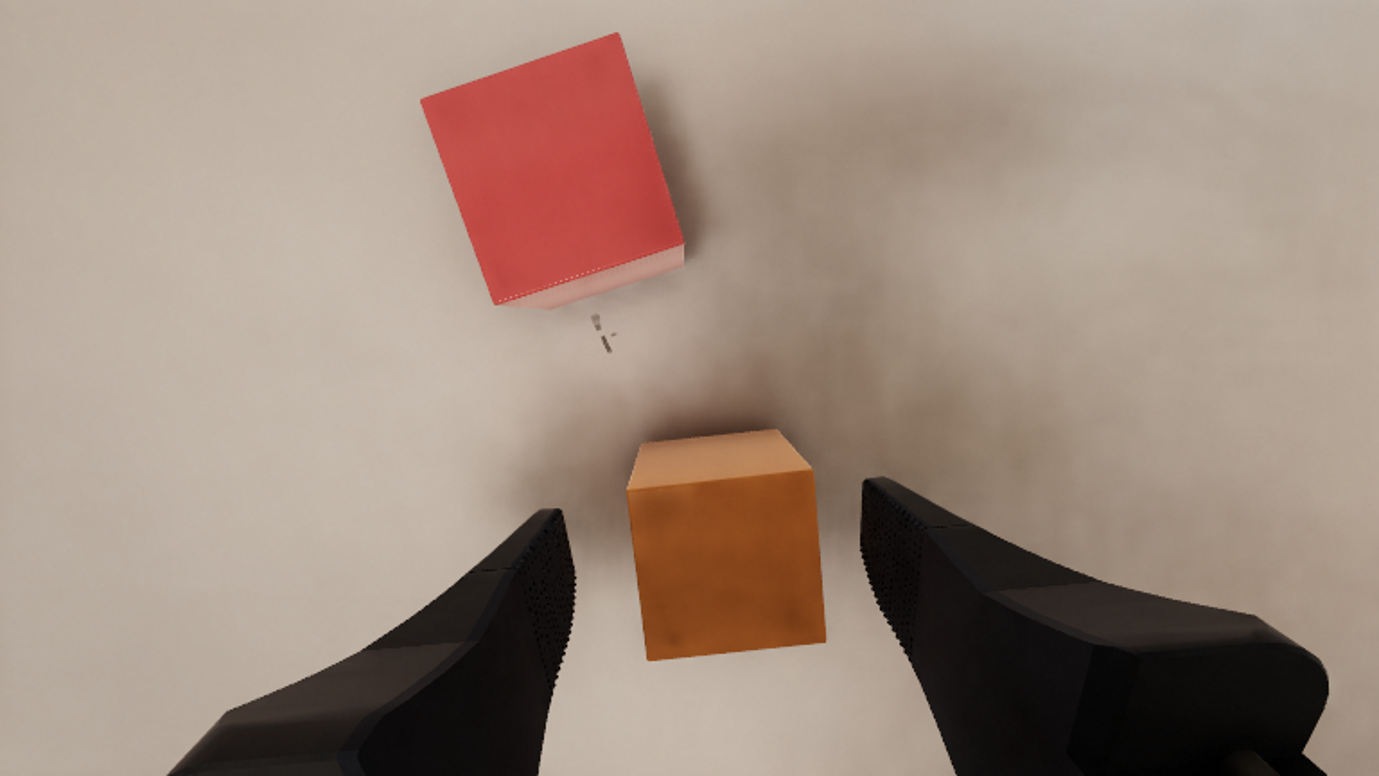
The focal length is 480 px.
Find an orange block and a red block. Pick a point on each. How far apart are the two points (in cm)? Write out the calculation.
Orange block: at (699, 545), depth: about 10.3 cm
Red block: at (535, 128), depth: about 9.1 cm
Difference across the image: about 8.8 cm
Depth difference = 10.3 - 9.1 = 1.2 cm
Distance = sqrt(difference across the image^2 + depth difference^2) = sqrt(8.8^2 + 1.2^2) = 8.9 cm
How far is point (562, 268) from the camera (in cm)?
9.5
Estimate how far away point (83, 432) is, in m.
0.138
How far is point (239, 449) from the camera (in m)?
0.139
